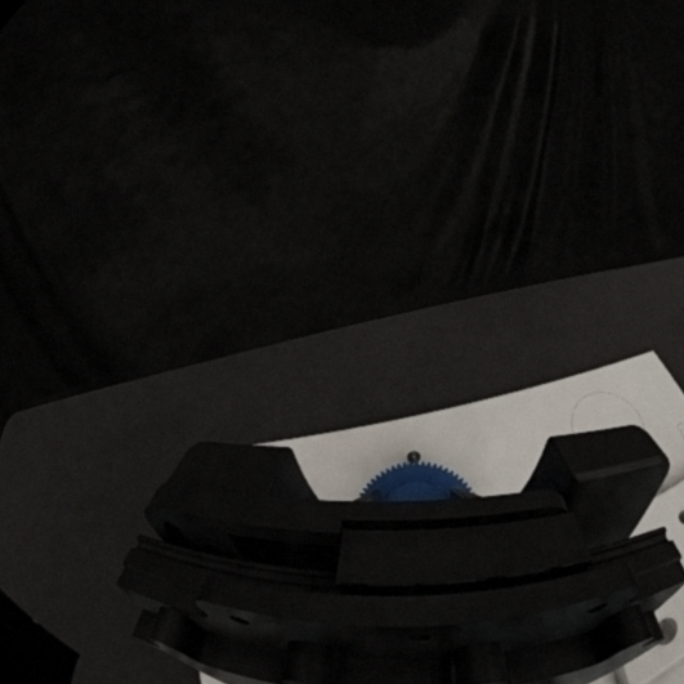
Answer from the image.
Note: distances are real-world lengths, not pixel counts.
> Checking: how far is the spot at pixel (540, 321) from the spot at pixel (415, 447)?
About 16.4 centimeters
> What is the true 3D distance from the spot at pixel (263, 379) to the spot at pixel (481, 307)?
About 20.1 centimeters
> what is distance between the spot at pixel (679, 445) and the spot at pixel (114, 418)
About 47.9 centimeters
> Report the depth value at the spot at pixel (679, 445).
About 15.4 centimeters
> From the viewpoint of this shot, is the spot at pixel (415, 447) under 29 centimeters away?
Yes
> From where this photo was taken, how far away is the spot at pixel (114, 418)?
About 28.4 centimeters
